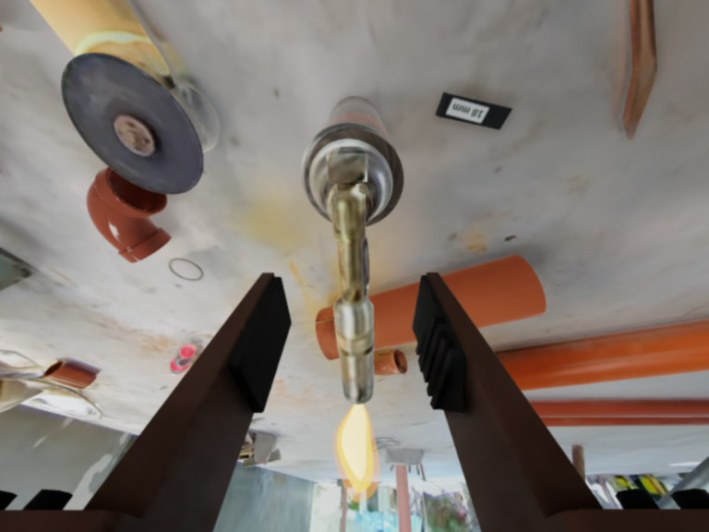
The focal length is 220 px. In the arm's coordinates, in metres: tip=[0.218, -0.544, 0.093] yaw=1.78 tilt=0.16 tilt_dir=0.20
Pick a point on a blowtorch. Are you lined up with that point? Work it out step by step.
Blowtorch: at (332, 180)
Going straight down, the gripper lands at: (351, 255)
Gap right in the picture: about -0.007 m
Gap up in the picture: about 0.033 m
Picture right, in the arm's axes = (cos(yaw), sin(yaw)) = (cos(1.78), sin(1.78)) = (-0.208, 0.978)
Picture up, in the arm's axes = (-sin(yaw), cos(yaw)) = (-0.978, -0.208)
Move = gap right * picture right + gap up * picture up = -0.007 * (-0.208, 0.978) + 0.033 * (-0.978, -0.208) = (-0.031, -0.014) m
New position = tip + move = (0.218, -0.544) + (-0.031, -0.014) = (0.187, -0.558) m
Length of the move = sqrt((-0.031)^2 + (-0.014)^2) = 0.034 m
Lined up (within 0.02 m)? 0.034 >= 0.02, so no
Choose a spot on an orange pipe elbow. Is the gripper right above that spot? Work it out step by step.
Orange pipe elbow: at (115, 199)
Going straight down, the gripper lands at: (351, 255)
Gap right in the picture: about -0.281 m
Gap up in the picture: about -0.048 m, ignoring height (the point only appears above the landing spot because of the viewpoint)
Picture right, in the arm's axes = (cos(yaw), sin(yaw)) = (cos(1.78), sin(1.78)) = (-0.208, 0.978)
Picture up, in the arm's axes = (-sin(yaw), cos(yaw)) = (-0.978, -0.208)
Move = gap right * picture right + gap up * picture up = -0.281 * (-0.208, 0.978) + (-0.048) * (-0.978, -0.208) = (0.105, -0.265) m
New position = tip + move = (0.218, -0.544) + (0.105, -0.265) = (0.323, -0.809) m
Length of the move = sqrt(0.105^2 + (-0.265)^2) = 0.285 m
Lined up (within 0.02 m)? 0.285 >= 0.02, so no
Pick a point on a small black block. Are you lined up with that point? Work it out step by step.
Small black block: at (492, 115)
Going straight down, the gripper lands at: (351, 255)
Gap right in the picture: about 0.155 m
Gap up in the picture: about 0.029 m
Picture right, in the arm's axes = (cos(yaw), sin(yaw)) = (cos(1.78), sin(1.78)) = (-0.208, 0.978)
Picture up, in the arm's axes = (-sin(yaw), cos(yaw)) = (-0.978, -0.208)
Move = gap right * picture right + gap up * picture up = 0.155 * (-0.208, 0.978) + 0.029 * (-0.978, -0.208) = (-0.061, 0.146) m
New position = tip + move = (0.218, -0.544) + (-0.061, 0.146) = (0.157, -0.398) m
Length of the move = sqrt((-0.061)^2 + 0.146^2) = 0.158 m
Lined up (within 0.02 m)? 0.158 >= 0.02, so no
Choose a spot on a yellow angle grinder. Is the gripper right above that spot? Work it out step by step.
Yellow angle grinder: at (120, 68)
Going straight down, the gripper lands at: (351, 255)
Gap right in the picture: about -0.172 m
Gap up in the picture: about 0.067 m
Picture right, in the arm's axes = (cos(yaw), sin(yaw)) = (cos(1.78), sin(1.78)) = (-0.208, 0.978)
Picture up, in the arm's axes = (-sin(yaw), cos(yaw)) = (-0.978, -0.208)
Move = gap right * picture right + gap up * picture up = -0.172 * (-0.208, 0.978) + 0.067 * (-0.978, -0.208) = (-0.030, -0.182) m
New position = tip + move = (0.218, -0.544) + (-0.030, -0.182) = (0.188, -0.726) m
Length of the move = sqrt((-0.030)^2 + (-0.182)^2) = 0.184 m
Lined up (within 0.02 m)? 0.184 >= 0.02, so no
